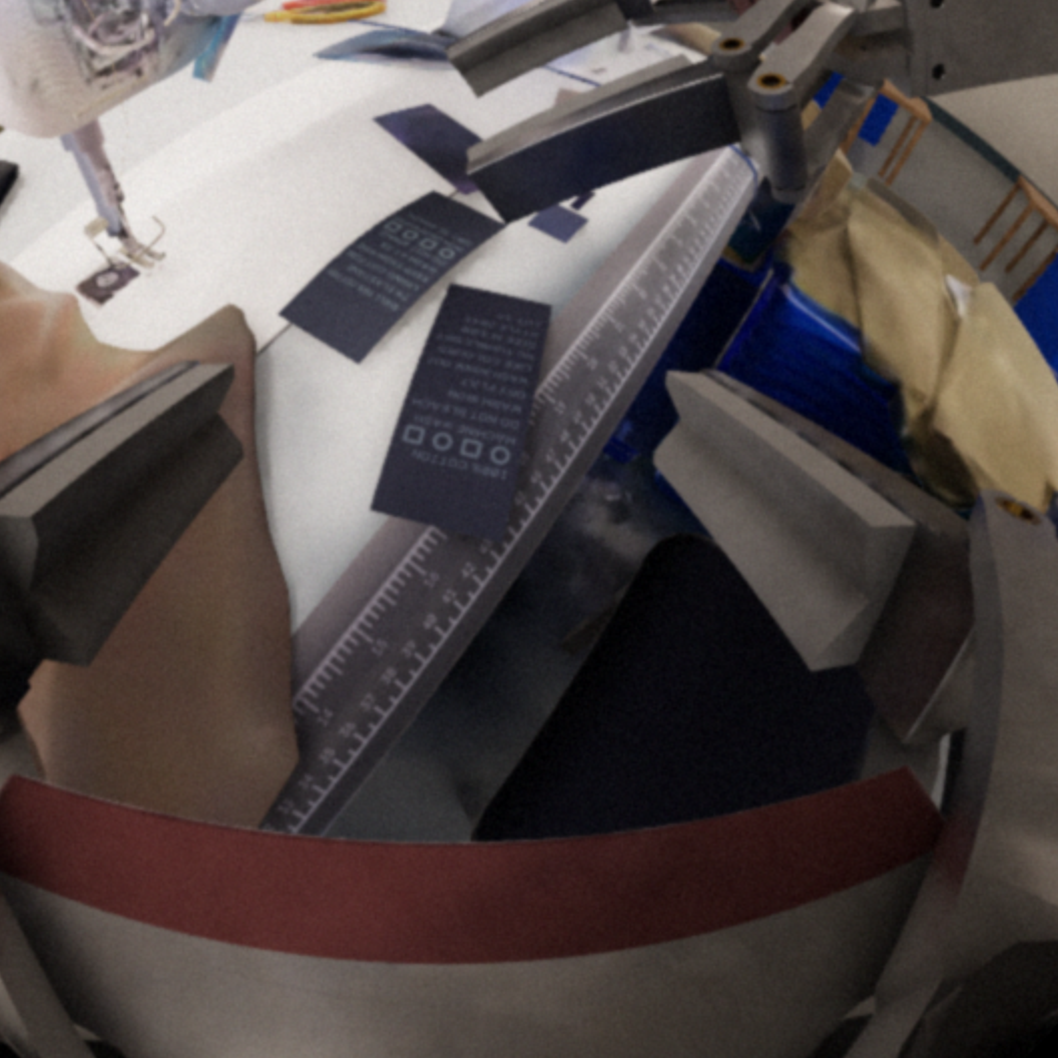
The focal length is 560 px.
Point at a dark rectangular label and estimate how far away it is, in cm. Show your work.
Location: (463, 397)
Edges: (406, 394), (528, 424)
Size in pixels = sqrt((528 - 406)^2 + (424 - 394)^2) = 126 px
Actual size ≈ 4.0 cm
Distance from the camera = focal length * actual size / size in pixels = 560 * 4.0 / 126 = 17.8 cm
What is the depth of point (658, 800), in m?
0.373
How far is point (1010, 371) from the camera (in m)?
0.473
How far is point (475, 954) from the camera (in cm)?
1.4
